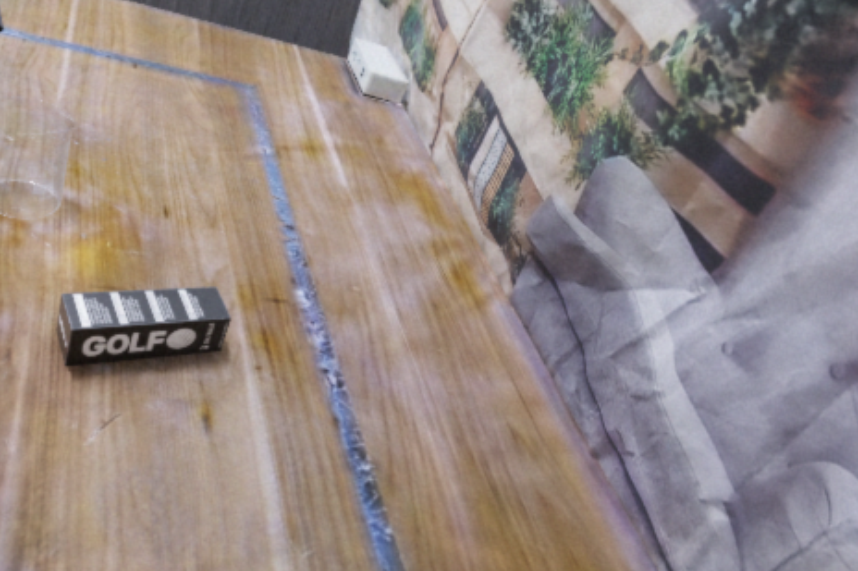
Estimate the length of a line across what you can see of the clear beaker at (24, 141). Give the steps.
Real size ≈ 11.7 cm
Opposite edges: (12, 217), (32, 98)
Size in the image = √((32 - 12)² + (217 - 98)²) = 121 px
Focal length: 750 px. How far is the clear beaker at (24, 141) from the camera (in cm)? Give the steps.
Depth = focal length · real size / size in the image = 750 · 11.7 / 121 = 72.5 cm
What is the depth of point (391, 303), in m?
0.854
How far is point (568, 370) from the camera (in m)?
0.853
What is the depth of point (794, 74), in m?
0.617
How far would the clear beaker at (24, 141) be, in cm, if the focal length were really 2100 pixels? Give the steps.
Depth = focal length · real size / size in the image = 2100 · 11.7 / 121 = 203.1 cm
